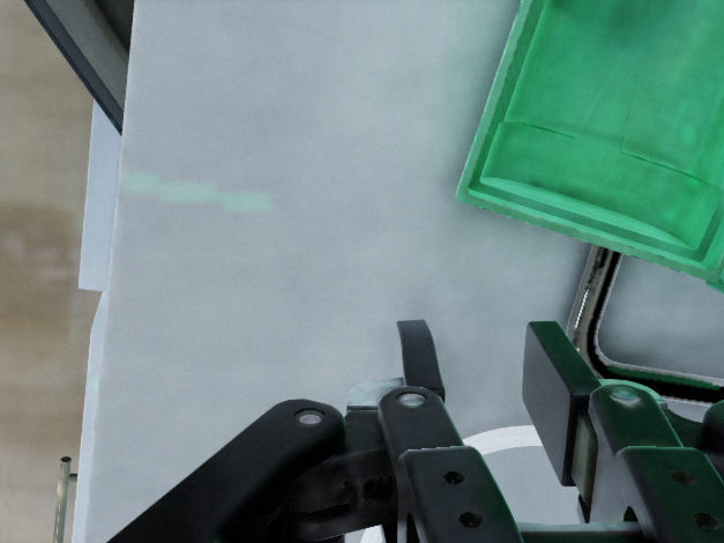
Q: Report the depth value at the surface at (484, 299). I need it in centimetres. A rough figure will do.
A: Roughly 24 cm.
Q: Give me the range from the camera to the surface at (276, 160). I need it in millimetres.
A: Depth: 210 mm.
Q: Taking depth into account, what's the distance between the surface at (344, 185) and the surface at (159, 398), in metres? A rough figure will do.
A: About 0.09 m apart.
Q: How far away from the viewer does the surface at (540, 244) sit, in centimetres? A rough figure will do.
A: Estimated at 24 cm.
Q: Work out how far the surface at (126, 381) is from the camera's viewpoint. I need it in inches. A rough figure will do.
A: Its depth is about 9 in.
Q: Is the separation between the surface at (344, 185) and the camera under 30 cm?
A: Yep.
